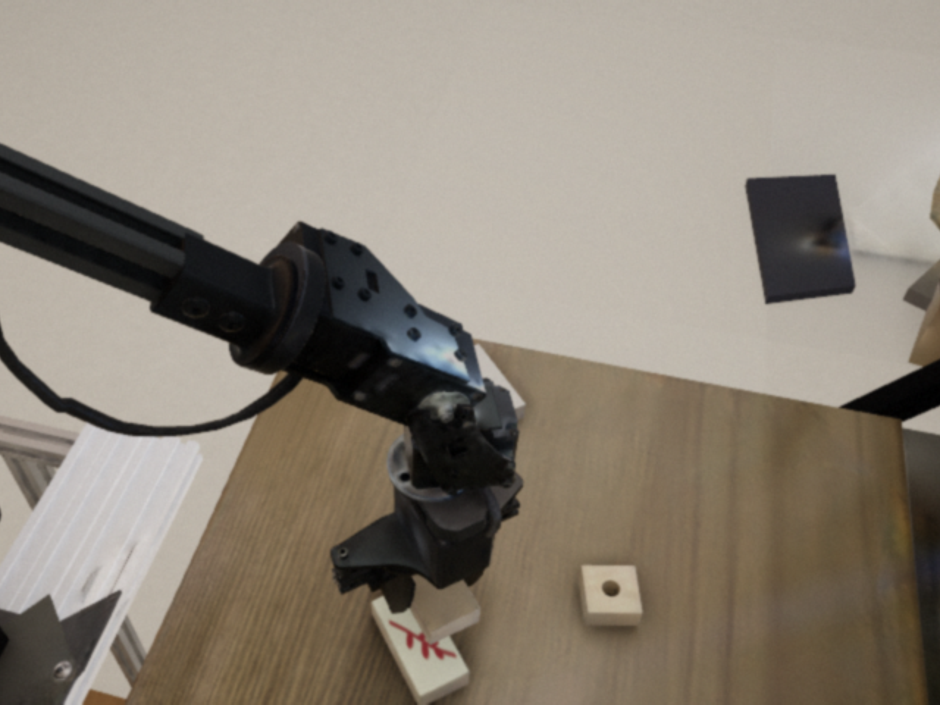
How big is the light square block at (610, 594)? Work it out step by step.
Physical size: about 3.2 cm
Opposite edges: (610, 565), (610, 625)
Size in pixels = 625 - 565 = 60 px
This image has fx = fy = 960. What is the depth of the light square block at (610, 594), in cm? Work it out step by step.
Depth = focal length * physical size / size in pixels = 960 * 3.2 / 60 = 51.2 cm
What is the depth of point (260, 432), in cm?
62.6
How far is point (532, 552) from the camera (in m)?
0.563
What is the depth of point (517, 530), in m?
0.574
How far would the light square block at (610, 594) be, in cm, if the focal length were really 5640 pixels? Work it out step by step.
Depth = focal length * physical size / size in pixels = 5640 * 3.2 / 60 = 300.8 cm
